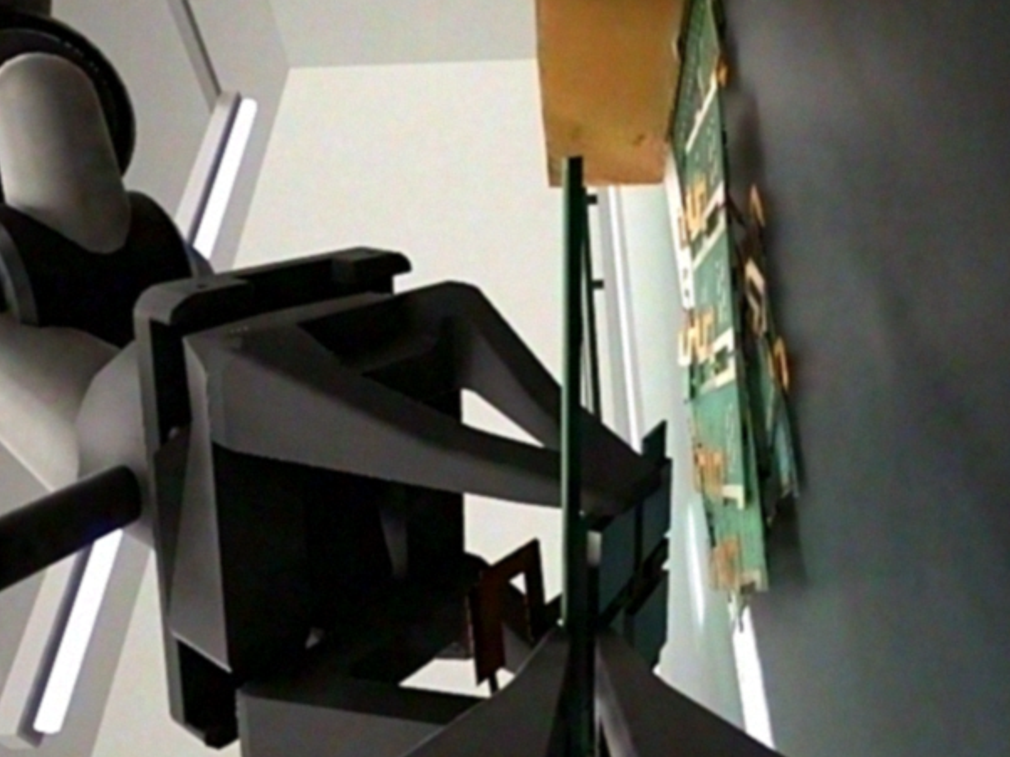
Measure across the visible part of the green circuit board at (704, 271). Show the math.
Actual span ≈ 16.3 cm
Edges: (694, 116), (720, 505)
Span in the image = √((720 − 694)² + (505 − 116)²) = 390 px
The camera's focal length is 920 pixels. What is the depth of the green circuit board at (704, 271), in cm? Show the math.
Depth = focal length × actual span ÷ span in the image = 920 × 16.3 ÷ 390 = 38.5 cm
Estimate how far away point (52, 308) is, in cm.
24.1
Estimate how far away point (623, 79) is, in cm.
54.4
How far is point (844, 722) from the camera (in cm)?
26.4
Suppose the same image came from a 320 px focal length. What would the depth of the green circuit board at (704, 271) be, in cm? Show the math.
Depth = focal length × actual span ÷ span in the image = 320 × 16.3 ÷ 390 = 13.4 cm
